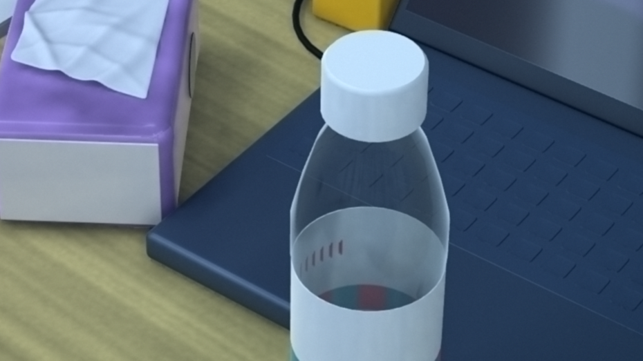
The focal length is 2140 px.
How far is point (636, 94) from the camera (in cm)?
107.1
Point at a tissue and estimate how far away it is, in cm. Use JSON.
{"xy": [122, 21], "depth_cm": 105.5}
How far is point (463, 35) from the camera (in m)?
1.12
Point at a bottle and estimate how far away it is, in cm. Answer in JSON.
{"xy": [378, 212], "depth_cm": 78.4}
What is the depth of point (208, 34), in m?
1.16
